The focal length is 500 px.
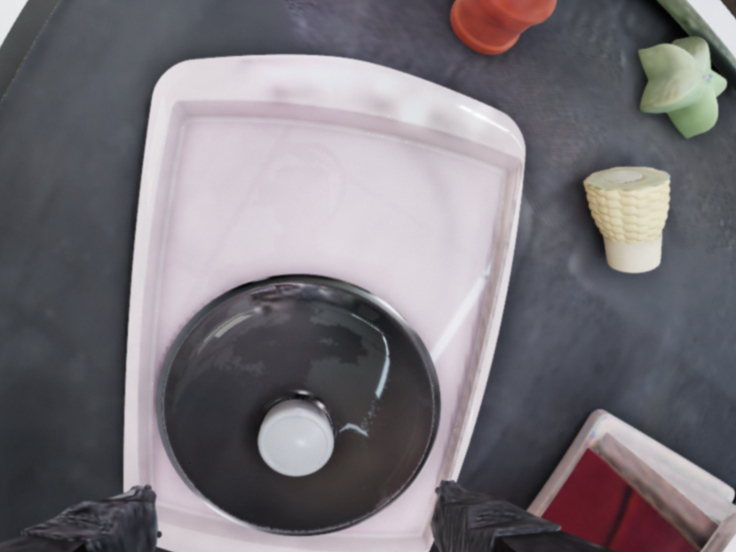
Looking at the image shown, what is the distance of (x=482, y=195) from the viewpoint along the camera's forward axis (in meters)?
0.20

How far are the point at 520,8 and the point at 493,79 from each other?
0.05 meters

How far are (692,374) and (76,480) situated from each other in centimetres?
32.5

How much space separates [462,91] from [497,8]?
0.155 feet

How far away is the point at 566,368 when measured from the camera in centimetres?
22.0

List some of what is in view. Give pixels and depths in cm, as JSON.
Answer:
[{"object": "black pot lid", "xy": [288, 379], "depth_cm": 18.6}, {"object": "green toy star fruit", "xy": [668, 71], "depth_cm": 19.1}, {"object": "pale yellow toy", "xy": [639, 197], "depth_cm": 17.4}]

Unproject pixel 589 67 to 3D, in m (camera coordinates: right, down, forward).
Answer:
(0.103, -0.097, 0.203)

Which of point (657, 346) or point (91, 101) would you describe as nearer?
point (91, 101)

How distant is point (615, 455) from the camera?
200 mm

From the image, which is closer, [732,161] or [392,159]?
[392,159]

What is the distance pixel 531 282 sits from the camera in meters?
0.21

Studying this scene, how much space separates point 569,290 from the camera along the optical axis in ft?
0.70

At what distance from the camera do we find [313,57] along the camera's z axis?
0.18 metres

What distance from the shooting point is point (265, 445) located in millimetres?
172

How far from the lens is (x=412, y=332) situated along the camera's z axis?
0.651ft

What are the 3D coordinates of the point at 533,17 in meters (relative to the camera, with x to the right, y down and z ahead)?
(0.059, -0.090, 0.153)
